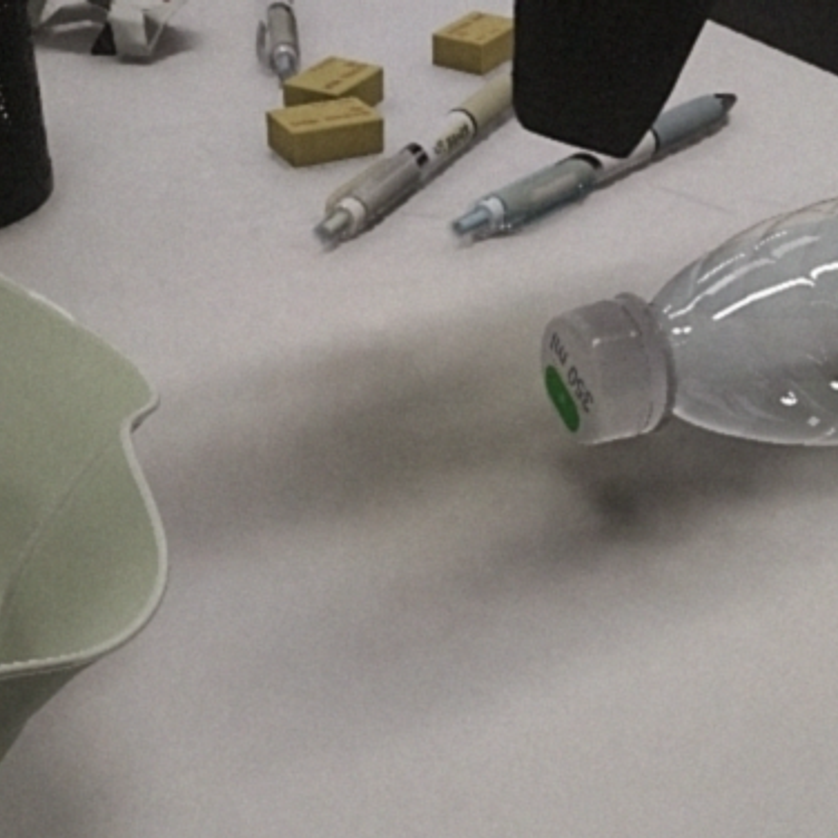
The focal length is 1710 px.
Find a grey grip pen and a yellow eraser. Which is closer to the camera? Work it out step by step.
Grey grip pen: pixel (286, 27), depth ≈ 62.0 cm
Yellow eraser: pixel (308, 123), depth ≈ 54.2 cm
Depths: 54.2 < 62.0
Closer: yellow eraser
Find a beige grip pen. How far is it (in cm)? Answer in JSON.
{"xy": [382, 181], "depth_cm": 51.3}
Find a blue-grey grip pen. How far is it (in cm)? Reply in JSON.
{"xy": [551, 192], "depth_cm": 52.4}
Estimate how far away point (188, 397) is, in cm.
42.3
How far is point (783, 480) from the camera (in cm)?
40.8
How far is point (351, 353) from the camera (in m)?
0.45
